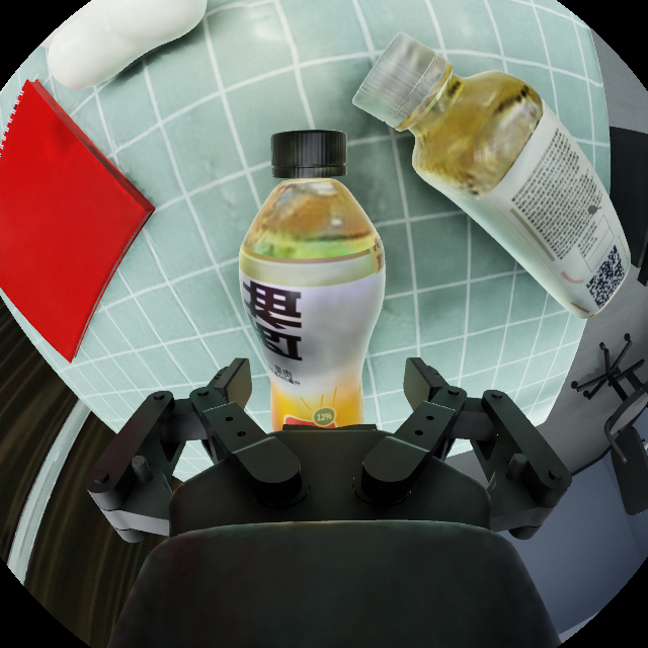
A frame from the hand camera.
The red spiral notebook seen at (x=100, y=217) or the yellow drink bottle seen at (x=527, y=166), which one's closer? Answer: The yellow drink bottle
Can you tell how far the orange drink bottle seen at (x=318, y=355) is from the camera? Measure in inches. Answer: 4.5 inches
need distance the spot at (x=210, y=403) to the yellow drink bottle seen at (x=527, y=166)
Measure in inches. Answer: 5.8 inches
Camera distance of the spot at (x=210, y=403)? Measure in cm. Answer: 9.4 centimeters
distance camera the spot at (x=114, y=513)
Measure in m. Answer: 0.047 meters
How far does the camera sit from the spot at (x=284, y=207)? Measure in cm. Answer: 9.3 centimeters
